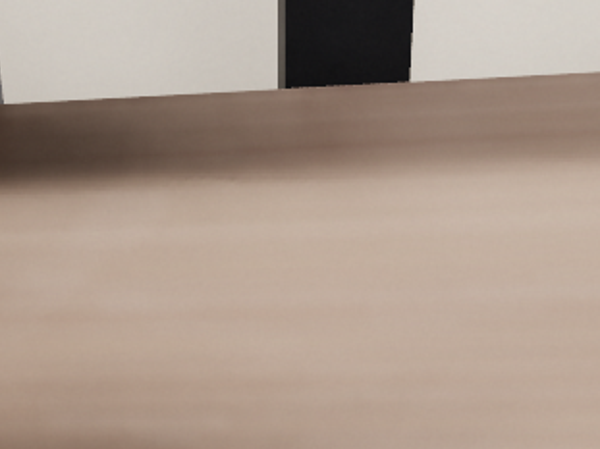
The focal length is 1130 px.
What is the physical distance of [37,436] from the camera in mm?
173

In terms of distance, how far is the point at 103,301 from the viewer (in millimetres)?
215

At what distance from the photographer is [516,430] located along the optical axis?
0.585 ft

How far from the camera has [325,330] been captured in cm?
20.5

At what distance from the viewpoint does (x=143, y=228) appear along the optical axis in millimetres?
246

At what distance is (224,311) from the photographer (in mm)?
212

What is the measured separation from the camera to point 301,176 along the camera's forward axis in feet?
0.892
